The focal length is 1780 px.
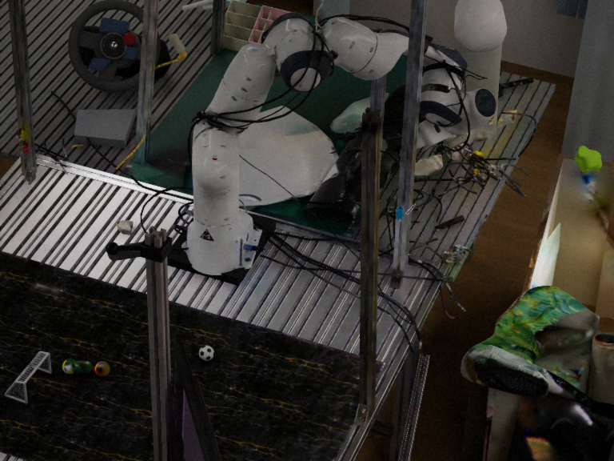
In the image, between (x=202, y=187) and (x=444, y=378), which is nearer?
(x=202, y=187)

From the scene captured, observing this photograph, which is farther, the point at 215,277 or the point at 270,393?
the point at 215,277

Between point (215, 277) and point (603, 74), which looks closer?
point (215, 277)

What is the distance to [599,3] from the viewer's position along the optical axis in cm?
573.4

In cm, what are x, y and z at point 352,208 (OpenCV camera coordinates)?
(11.8, -5.6, 455.0)

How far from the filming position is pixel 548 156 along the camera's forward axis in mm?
6055

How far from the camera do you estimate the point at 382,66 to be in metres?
4.080

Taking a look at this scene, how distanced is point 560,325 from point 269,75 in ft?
3.465

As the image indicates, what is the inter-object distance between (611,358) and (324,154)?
957 millimetres

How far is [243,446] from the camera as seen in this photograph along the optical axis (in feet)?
12.973

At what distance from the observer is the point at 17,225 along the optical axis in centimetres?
452.9

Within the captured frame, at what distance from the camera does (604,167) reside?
514.3 centimetres

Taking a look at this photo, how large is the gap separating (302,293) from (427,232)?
0.437 meters

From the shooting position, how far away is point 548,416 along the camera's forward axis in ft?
14.326

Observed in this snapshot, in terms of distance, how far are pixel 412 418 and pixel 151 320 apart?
102.8cm

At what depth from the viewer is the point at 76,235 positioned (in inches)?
177.31

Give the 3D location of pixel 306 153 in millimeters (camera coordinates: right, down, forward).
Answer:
(-1, -210, 4832)
